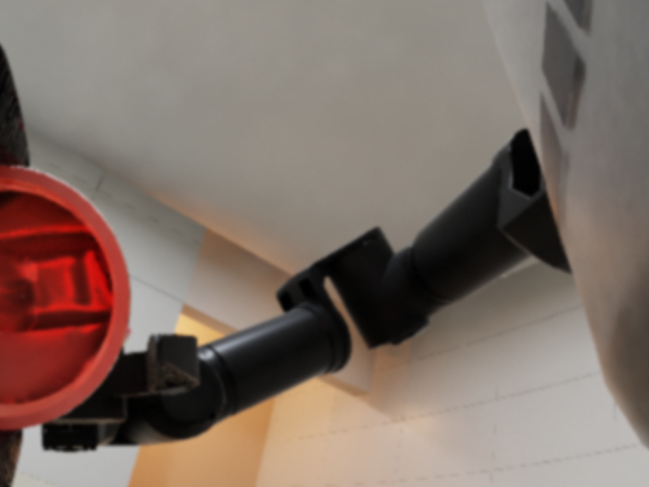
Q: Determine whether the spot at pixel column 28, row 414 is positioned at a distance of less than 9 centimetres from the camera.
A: No
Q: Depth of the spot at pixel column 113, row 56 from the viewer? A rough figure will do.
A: Roughly 193 centimetres
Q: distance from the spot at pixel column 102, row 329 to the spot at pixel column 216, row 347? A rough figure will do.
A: Roughly 34 centimetres
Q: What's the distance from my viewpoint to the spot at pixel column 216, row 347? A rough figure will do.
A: Roughly 52 centimetres
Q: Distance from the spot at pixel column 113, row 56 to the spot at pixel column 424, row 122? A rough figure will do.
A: Roughly 116 centimetres
